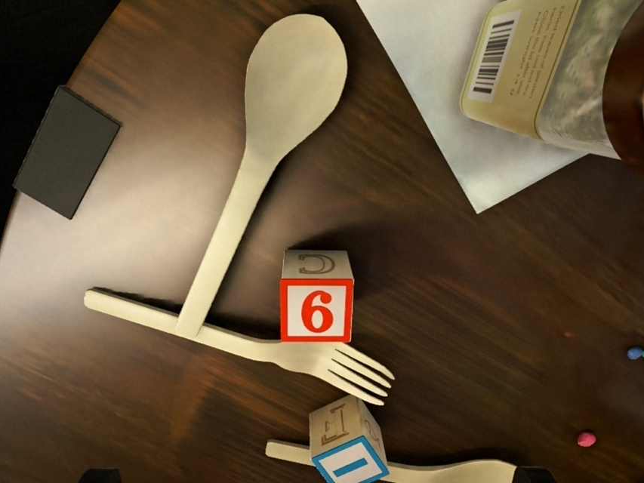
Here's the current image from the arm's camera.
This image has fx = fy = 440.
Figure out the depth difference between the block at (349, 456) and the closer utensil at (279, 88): 3.3 cm
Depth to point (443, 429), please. 24.2 cm
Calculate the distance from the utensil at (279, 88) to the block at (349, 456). 16.8 cm
